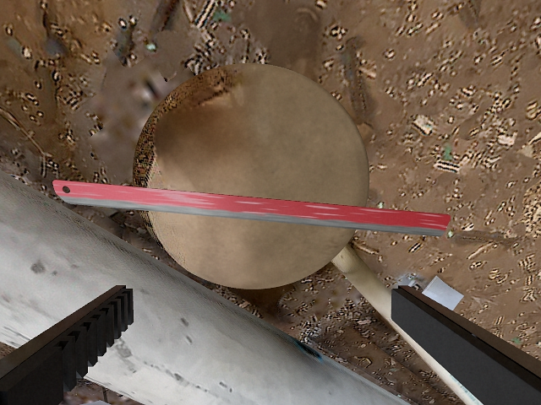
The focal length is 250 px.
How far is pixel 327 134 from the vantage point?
168 millimetres

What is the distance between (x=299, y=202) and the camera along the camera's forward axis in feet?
0.59

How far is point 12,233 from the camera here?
0.17 meters

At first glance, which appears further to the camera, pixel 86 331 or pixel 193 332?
pixel 193 332

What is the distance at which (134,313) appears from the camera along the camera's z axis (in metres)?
0.20

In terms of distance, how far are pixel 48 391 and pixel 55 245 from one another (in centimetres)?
18.9

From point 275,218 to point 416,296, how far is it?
4.37 inches

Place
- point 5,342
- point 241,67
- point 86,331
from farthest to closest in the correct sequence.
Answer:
point 5,342 > point 241,67 > point 86,331

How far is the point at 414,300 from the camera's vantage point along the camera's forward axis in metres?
0.08

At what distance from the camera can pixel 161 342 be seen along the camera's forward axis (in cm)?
19.8

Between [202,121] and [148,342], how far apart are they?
182 millimetres

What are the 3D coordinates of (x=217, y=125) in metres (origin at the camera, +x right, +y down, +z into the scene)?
(-0.036, -0.052, 0.161)

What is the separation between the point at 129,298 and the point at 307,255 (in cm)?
14.5

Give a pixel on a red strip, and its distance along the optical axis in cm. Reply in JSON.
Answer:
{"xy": [260, 213], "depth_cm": 18.1}

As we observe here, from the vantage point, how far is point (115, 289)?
0.264 feet

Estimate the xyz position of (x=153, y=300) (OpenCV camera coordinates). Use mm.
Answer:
(-103, 86, 207)

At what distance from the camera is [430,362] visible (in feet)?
1.07

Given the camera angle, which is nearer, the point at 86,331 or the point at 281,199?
the point at 86,331
